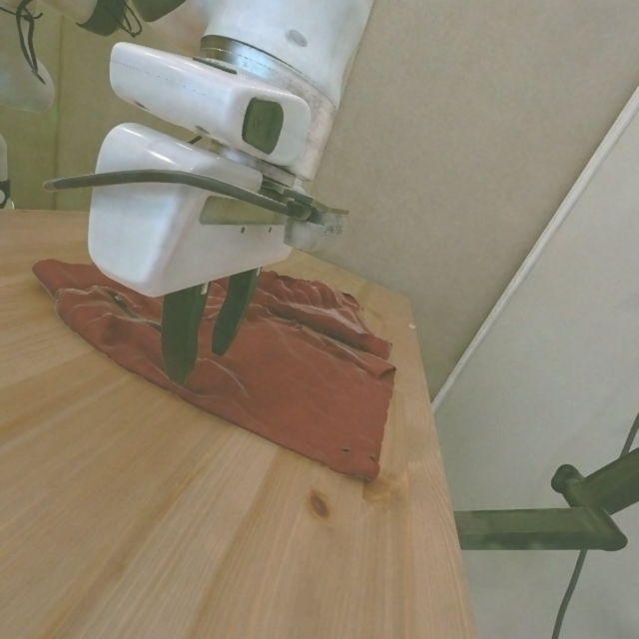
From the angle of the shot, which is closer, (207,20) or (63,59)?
(207,20)

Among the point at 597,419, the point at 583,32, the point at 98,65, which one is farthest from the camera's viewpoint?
the point at 98,65

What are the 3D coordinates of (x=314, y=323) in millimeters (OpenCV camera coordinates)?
(-9, 7, 495)

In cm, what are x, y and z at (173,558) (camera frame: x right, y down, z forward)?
(-8.1, 13.3, 16.6)

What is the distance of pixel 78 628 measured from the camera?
13.2 centimetres

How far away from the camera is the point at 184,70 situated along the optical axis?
119 mm

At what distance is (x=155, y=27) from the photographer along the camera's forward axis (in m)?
0.202

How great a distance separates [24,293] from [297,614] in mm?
389

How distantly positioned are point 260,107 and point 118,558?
237 mm

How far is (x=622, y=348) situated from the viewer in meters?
0.514

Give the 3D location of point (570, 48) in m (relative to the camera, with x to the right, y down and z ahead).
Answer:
(0.671, -0.725, 0.796)

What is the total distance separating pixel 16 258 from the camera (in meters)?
0.370

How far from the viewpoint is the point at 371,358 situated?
466mm

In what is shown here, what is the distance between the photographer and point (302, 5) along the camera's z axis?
0.483 ft

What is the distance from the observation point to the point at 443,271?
1.038 m

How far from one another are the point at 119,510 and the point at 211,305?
29.0 centimetres

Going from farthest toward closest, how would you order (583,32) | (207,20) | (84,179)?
(583,32)
(207,20)
(84,179)

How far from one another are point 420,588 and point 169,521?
0.558ft

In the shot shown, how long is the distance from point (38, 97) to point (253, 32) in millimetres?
753

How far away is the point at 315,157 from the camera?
192 millimetres

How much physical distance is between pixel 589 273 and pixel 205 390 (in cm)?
83.3

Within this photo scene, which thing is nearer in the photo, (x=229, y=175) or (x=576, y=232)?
(x=229, y=175)

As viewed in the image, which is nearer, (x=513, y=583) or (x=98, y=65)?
(x=513, y=583)
